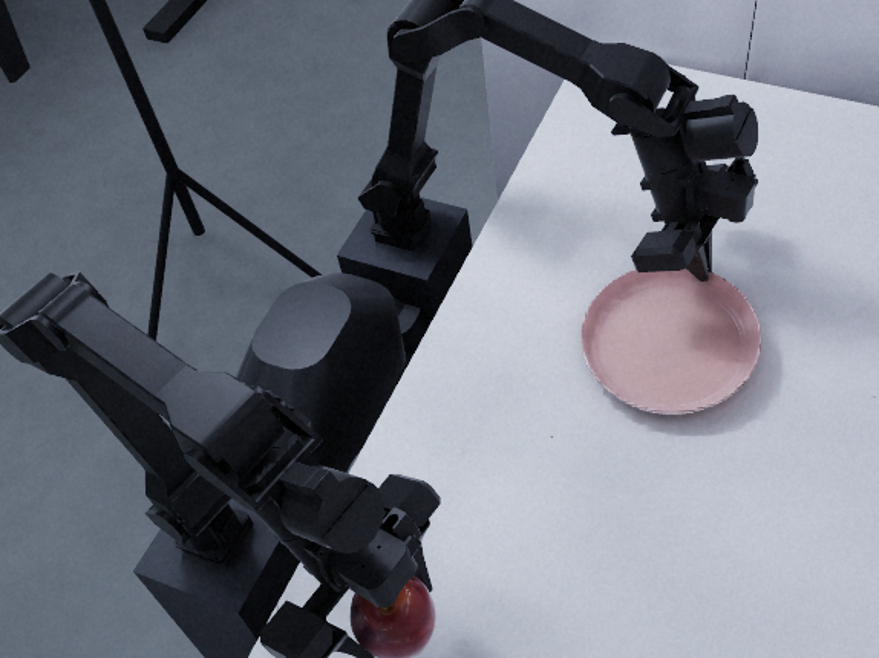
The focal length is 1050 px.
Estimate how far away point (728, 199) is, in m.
1.119
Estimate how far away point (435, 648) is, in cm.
100.5
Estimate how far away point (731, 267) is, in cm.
127.2
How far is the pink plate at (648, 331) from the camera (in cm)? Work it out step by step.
Real size: about 20.1 cm
Edges: (580, 341), (760, 341)
Size in pixels = 760 - 580 = 180 px
Distance = focal length * real size / size in pixels = 1050 * 20.1 / 180 = 117.2 cm
